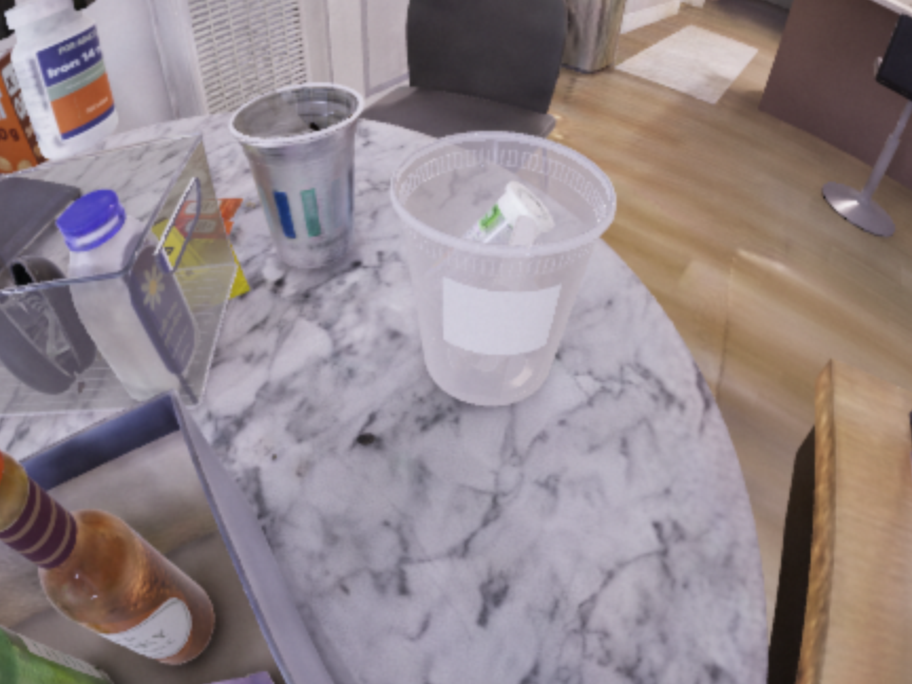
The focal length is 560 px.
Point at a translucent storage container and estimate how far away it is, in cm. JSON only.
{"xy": [499, 298], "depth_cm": 26.6}
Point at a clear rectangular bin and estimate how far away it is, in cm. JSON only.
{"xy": [70, 326], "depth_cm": 25.4}
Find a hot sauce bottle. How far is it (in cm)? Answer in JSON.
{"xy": [100, 556], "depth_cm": 16.6}
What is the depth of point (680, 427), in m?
0.355
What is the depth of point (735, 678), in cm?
25.7
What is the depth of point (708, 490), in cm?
32.8
